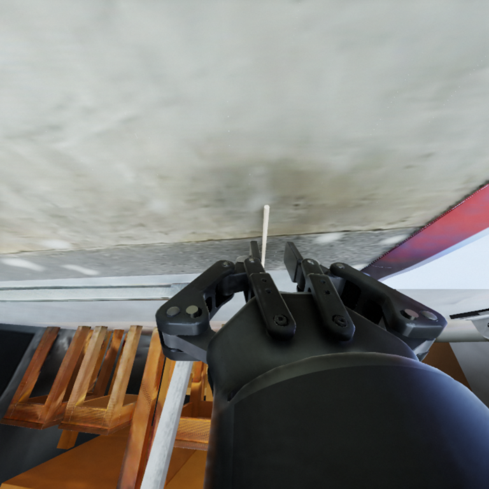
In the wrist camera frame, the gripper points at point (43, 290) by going down.
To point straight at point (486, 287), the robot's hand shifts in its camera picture down.
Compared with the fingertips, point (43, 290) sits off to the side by 39.4cm left.
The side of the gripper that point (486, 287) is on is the right.
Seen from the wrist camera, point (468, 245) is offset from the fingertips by 21.1cm right.
